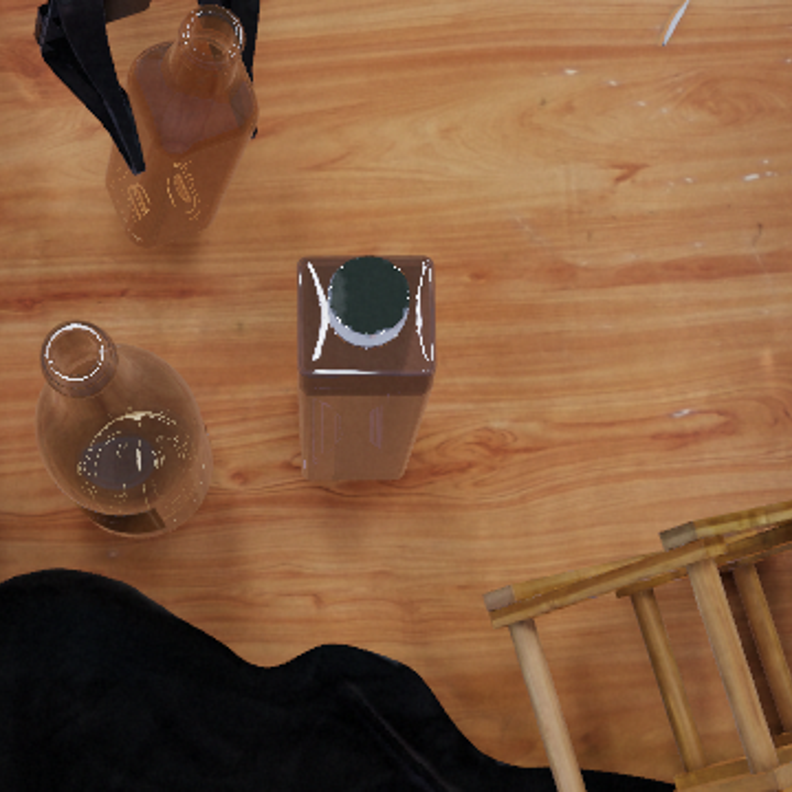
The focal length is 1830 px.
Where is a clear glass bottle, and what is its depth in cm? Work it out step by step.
Location: (207, 108)
Endpoints: (134, 116), (248, 141)
Apparent size = sqrt((248 - 134)^2 + (141 - 116)^2) = 117 px
Real size ≈ 5.6 cm
Distance from the camera = focal length * real size / apparent size = 1830 * 5.6 / 117 = 87.6 cm
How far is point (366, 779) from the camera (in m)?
1.001
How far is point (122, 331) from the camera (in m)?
1.063
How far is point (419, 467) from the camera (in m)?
1.056
